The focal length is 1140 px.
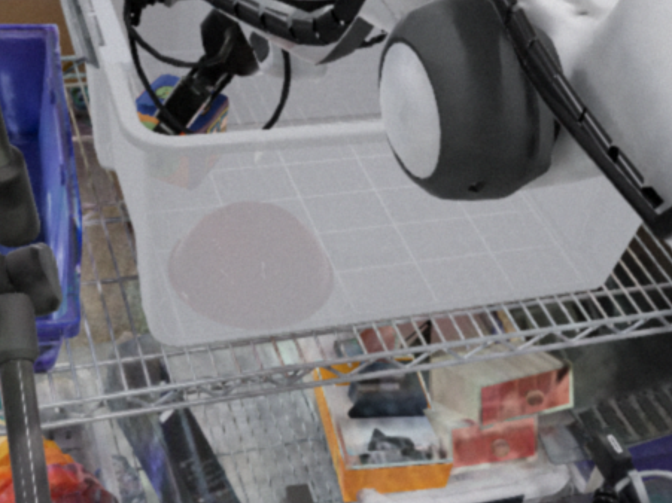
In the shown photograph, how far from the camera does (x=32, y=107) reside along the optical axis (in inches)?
47.07

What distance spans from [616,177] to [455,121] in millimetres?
95

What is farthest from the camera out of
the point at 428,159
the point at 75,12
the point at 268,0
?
the point at 75,12

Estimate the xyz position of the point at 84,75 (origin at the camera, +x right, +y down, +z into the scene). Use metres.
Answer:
(-0.299, -0.210, 1.357)

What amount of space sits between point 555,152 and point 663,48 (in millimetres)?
92

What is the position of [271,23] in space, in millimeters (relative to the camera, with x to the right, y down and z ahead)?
(-34, -121, 603)

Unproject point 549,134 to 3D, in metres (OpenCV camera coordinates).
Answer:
(0.095, -0.052, 0.504)

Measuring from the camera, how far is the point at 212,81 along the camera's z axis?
3.503 feet

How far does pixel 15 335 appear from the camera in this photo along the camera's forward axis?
54.6 centimetres

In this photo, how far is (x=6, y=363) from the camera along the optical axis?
0.54 meters

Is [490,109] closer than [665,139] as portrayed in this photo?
No

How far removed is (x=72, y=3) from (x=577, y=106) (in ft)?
2.02

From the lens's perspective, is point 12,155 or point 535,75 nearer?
point 535,75

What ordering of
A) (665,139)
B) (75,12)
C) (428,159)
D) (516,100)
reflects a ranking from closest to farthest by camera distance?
(665,139) → (516,100) → (428,159) → (75,12)

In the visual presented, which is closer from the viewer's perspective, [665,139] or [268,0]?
[665,139]

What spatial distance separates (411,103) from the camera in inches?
21.02

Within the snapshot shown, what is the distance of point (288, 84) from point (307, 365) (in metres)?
0.25

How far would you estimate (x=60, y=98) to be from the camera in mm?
1052

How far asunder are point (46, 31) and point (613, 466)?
0.69 meters

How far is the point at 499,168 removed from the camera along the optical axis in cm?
52.6

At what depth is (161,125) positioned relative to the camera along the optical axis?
3.627 feet

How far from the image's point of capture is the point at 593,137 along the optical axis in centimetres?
45.7

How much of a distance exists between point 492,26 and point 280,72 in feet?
1.63
